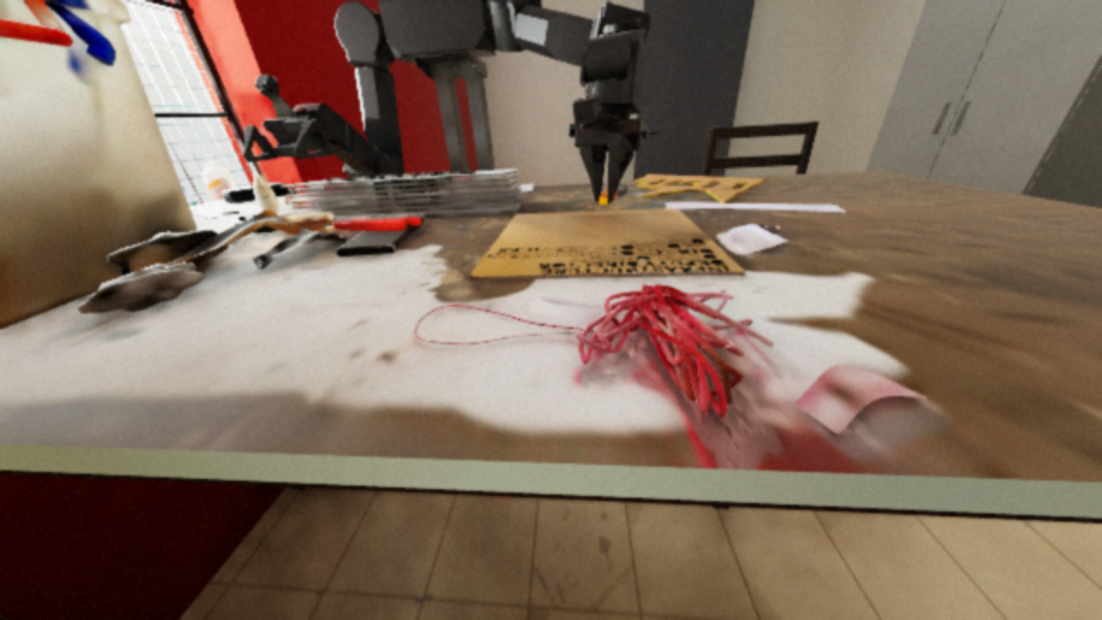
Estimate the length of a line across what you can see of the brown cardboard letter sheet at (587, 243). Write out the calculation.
Actual span ≈ 29.1 cm
Edge pixels: (492, 246), (714, 241)
Apparent span = √((714 − 492)² + (246 − 241)²) = 222 px
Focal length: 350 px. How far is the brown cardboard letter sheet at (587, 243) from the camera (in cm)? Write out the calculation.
Depth = focal length × actual span ÷ apparent span = 350 × 29.1 ÷ 222 = 45.9 cm
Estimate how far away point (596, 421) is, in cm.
19.7
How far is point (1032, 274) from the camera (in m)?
0.327
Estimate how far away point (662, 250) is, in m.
0.423
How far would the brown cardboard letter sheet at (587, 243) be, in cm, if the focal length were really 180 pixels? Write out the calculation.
Depth = focal length × actual span ÷ apparent span = 180 × 29.1 ÷ 222 = 23.6 cm
